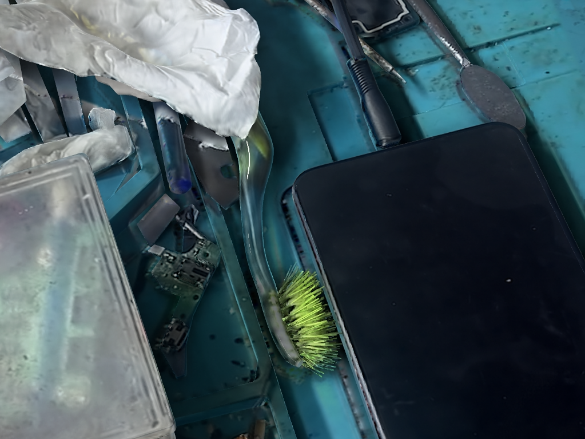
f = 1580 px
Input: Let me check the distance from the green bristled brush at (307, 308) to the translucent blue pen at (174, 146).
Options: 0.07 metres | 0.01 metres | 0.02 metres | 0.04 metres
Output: 0.07 metres
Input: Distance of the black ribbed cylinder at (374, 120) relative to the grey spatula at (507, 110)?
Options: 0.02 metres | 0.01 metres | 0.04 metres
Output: 0.04 metres
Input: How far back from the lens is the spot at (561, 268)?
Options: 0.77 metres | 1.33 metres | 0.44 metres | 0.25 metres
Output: 0.44 metres
